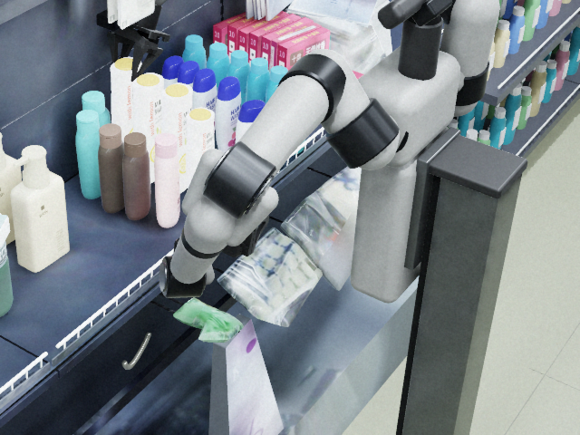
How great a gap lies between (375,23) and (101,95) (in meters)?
0.82

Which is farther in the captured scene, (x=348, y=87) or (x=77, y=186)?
(x=77, y=186)

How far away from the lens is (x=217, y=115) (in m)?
2.24

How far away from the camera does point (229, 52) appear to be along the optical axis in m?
2.48

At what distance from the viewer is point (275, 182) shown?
222.5 cm

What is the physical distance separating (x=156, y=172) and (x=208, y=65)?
0.38 meters

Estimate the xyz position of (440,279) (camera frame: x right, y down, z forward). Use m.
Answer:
(0.250, 0.103, 1.902)

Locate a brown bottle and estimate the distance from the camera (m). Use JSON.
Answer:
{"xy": [133, 205], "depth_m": 2.075}

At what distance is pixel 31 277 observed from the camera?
6.451 ft

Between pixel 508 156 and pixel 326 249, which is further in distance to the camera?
pixel 326 249

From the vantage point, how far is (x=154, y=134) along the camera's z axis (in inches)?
84.22

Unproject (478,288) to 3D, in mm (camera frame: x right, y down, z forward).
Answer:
(308, 116, 1867)

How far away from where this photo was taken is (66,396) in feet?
8.14

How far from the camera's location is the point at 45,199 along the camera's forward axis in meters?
1.92

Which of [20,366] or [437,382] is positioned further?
[437,382]

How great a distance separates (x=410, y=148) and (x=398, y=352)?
146.4cm

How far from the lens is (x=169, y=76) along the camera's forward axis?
228.8cm

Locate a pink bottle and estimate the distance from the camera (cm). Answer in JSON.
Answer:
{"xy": [171, 210], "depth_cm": 206.5}

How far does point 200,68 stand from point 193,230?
88.8cm
